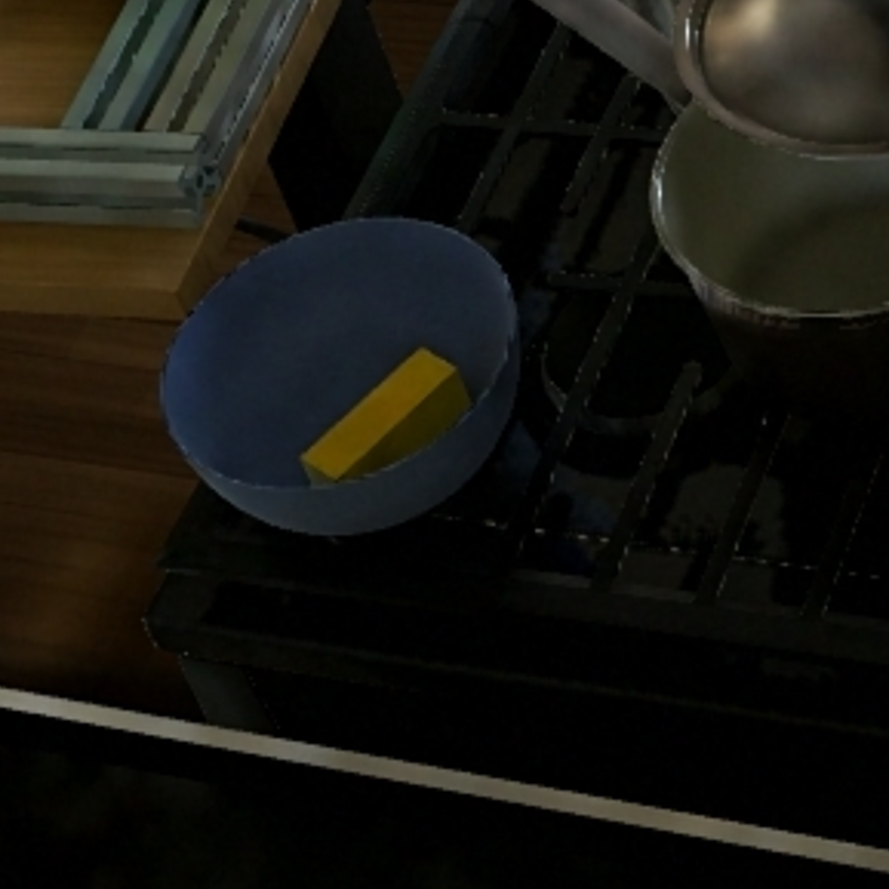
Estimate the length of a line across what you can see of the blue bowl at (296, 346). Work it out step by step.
True span ≈ 17.4 cm
Opposite edges: (160, 376), (519, 376)
Apparent span = 519 - 160 = 359 px
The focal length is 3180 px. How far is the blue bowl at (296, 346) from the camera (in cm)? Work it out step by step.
Depth = focal length × true span / apparent span = 3180 × 17.4 / 359 = 154.1 cm
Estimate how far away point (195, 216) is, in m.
1.738
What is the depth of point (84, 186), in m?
1.737
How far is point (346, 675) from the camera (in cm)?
149.2
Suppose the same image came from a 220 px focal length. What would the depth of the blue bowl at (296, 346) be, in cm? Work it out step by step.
Depth = focal length × true span / apparent span = 220 × 17.4 / 359 = 10.7 cm
